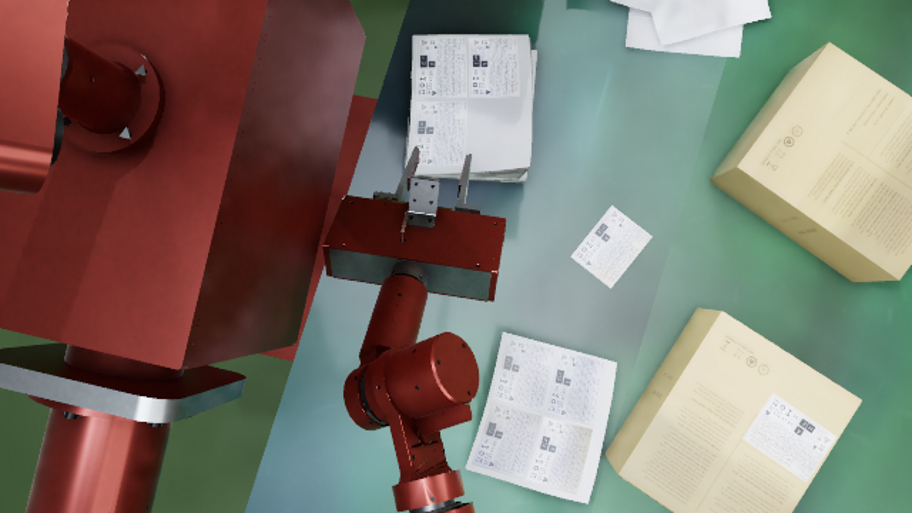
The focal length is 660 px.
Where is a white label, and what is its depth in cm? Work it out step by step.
Position in the image: (610, 234)
Edge pixels: (591, 272), (632, 220)
Apparent span = sqrt((632 - 591)^2 + (272 - 220)^2) = 66 px
Physical span ≈ 8.1 cm
Depth = focal length * physical span / apparent span = 660 * 8.1 / 66 = 81.0 cm
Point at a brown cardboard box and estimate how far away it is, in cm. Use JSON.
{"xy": [822, 110], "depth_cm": 72.3}
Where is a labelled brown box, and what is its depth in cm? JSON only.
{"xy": [774, 428], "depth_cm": 70.5}
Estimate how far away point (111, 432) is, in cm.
44.9
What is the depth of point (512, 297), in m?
0.820
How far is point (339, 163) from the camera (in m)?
1.361
